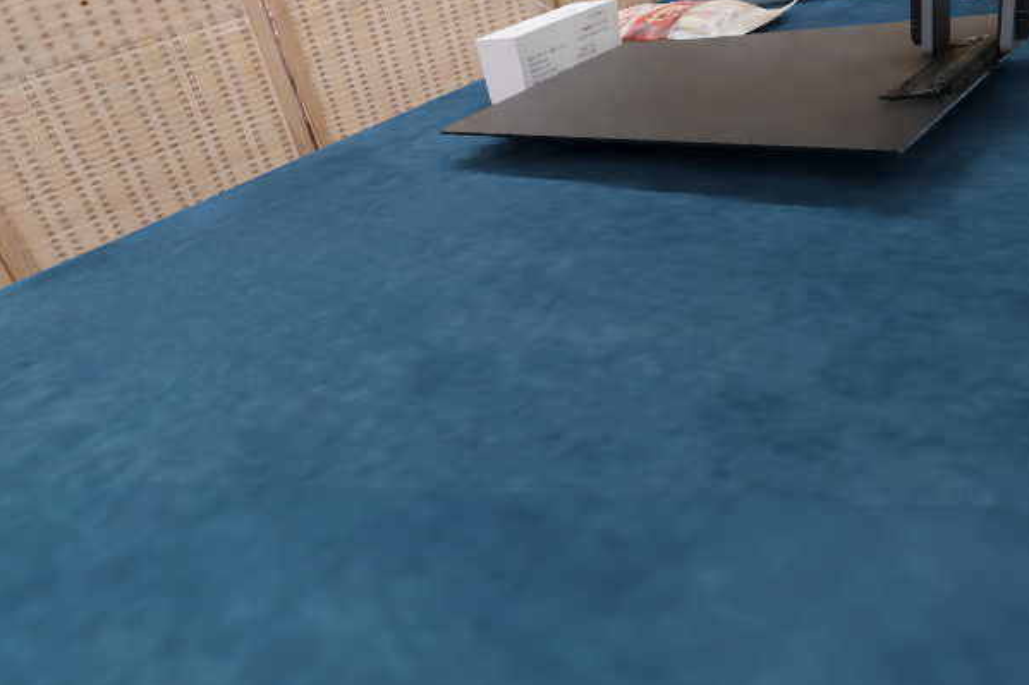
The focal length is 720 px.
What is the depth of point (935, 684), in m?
0.14
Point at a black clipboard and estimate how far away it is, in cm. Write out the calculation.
Location: (866, 69)
Edges: (452, 123), (980, 81)
Size in the image = sqrt((980 - 452)**2 + (123 - 81)**2) = 530 px
True size ~ 32.3 cm
Depth = focal length * true size / size in the image = 720 * 32.3 / 530 = 43.9 cm
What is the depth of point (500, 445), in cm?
24.0
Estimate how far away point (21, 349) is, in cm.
42.9
